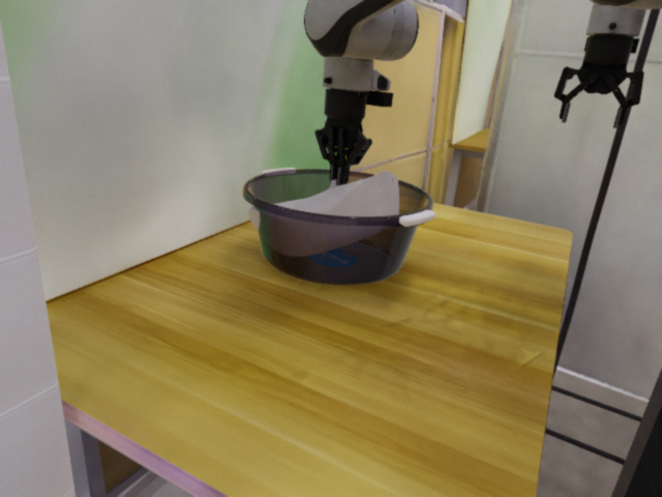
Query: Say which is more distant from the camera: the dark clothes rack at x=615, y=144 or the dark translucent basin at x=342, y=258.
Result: dark clothes rack
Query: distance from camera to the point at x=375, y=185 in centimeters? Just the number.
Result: 83.6
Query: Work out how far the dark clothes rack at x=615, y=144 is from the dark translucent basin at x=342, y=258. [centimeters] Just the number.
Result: 85.3
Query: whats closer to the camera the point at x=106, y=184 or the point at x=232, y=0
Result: point at x=106, y=184
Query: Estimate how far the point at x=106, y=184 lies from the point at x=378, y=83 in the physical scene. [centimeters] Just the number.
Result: 51.0
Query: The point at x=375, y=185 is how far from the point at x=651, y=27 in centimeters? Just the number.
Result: 82.5
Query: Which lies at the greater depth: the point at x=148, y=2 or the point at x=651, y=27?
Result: point at x=651, y=27
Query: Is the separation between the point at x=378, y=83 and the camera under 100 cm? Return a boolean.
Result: True
